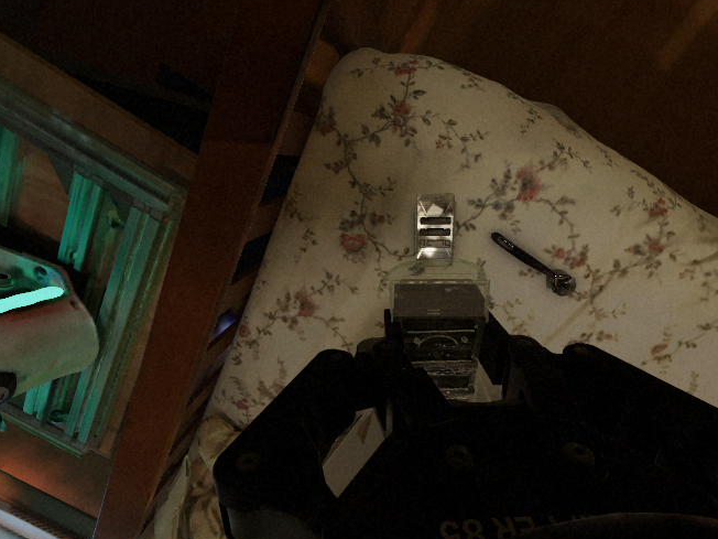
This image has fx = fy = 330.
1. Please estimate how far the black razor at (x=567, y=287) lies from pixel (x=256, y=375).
47.6 cm.
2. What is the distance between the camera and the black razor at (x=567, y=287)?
38.8 cm.
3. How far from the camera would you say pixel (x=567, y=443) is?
6.8 cm.
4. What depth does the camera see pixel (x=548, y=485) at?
6.5 cm.
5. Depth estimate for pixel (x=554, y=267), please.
40.5 cm.
